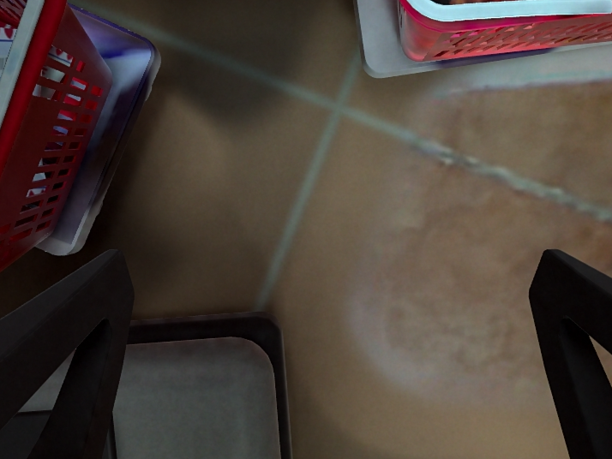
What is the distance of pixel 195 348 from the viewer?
48.2 cm

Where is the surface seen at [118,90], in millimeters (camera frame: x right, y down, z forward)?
(-181, -134, 508)

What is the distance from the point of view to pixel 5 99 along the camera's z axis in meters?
0.29

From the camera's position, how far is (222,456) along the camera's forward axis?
18.01 inches

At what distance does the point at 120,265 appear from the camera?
0.361 ft

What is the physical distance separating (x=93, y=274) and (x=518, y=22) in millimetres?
291

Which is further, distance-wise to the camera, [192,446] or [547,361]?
[192,446]

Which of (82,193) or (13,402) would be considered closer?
(13,402)

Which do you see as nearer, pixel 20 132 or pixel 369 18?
pixel 20 132

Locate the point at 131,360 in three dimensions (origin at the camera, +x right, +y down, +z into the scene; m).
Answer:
(-0.157, 0.118, 0.471)

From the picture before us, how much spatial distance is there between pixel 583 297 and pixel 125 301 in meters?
0.09

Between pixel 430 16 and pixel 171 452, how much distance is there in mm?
400

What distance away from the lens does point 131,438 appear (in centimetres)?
45.6

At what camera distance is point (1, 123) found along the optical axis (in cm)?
29.7

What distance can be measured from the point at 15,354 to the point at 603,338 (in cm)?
9.3

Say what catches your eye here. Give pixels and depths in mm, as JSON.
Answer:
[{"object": "red basket", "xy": [10, 177], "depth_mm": 349}]

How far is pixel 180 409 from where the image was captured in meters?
0.46

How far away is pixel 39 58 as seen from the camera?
11.69 inches
